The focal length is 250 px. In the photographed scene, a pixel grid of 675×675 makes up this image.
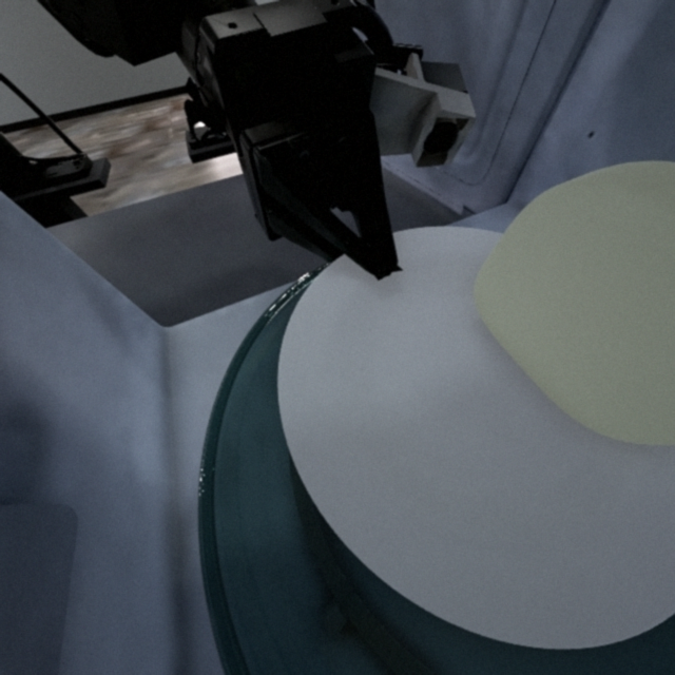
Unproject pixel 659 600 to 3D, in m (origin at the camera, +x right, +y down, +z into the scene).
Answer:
(0.083, 0.068, 0.064)

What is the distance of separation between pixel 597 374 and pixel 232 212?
382mm

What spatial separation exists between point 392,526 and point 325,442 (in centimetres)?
3.2

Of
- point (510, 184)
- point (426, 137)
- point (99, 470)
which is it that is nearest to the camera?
point (99, 470)

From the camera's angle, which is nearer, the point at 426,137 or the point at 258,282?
the point at 426,137

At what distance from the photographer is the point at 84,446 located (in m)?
0.078

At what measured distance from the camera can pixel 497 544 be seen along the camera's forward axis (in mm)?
72

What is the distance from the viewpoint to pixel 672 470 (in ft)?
0.256

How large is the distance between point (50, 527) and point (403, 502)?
9.4 cm

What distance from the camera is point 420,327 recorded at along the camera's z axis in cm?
11.7

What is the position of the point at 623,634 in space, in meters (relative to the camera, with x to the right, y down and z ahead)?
(0.071, 0.074, 0.061)

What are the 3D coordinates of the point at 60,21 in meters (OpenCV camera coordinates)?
(-0.168, -0.192, 0.149)

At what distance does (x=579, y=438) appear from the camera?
90 mm

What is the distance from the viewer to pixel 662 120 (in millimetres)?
119

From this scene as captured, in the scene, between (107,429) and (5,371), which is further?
(107,429)

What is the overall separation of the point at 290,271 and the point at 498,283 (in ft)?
0.663

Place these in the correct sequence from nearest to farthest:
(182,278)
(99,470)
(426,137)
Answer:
(99,470), (426,137), (182,278)

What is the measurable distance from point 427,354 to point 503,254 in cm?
4.7

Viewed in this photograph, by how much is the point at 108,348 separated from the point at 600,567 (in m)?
0.184

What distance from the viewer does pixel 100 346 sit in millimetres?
101

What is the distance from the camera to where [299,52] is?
9.5 centimetres

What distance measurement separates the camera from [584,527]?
0.073m

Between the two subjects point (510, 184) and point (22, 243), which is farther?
point (510, 184)
